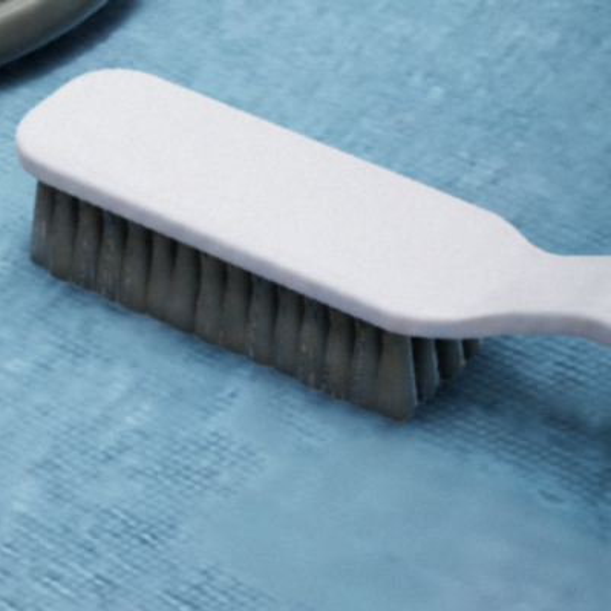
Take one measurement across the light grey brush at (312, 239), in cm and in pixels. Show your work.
Actual size ≈ 4.4 cm
Edges: (263, 365), (347, 153)
Apparent size = √((347 − 263)² + (365 − 153)²) = 228 px
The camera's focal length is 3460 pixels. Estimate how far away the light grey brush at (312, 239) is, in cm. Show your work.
Depth = focal length × actual size / apparent size = 3460 × 4.4 / 228 = 66.8 cm
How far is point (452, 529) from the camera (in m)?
0.618
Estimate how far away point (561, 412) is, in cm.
64.4
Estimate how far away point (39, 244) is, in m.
0.679
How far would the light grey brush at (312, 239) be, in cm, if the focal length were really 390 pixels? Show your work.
Depth = focal length × actual size / apparent size = 390 × 4.4 / 228 = 7.5 cm
